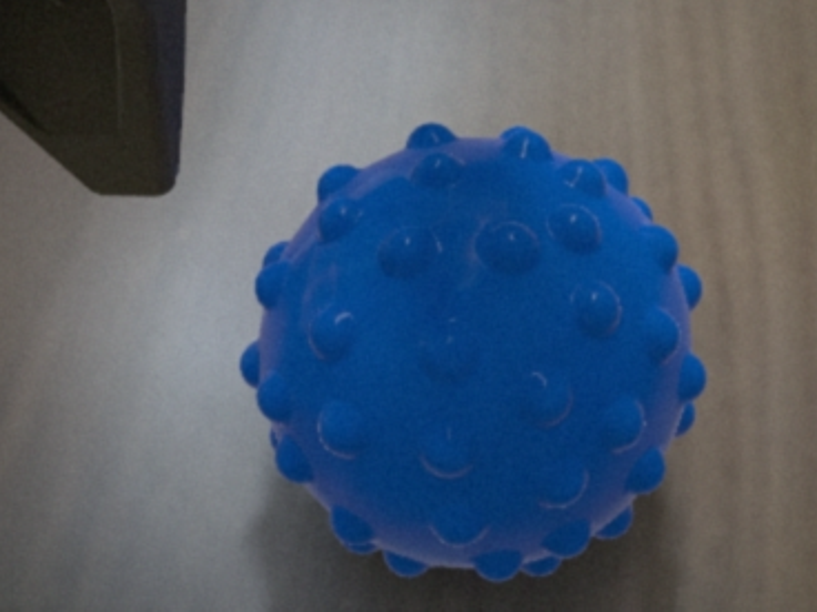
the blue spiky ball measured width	2.3 inches
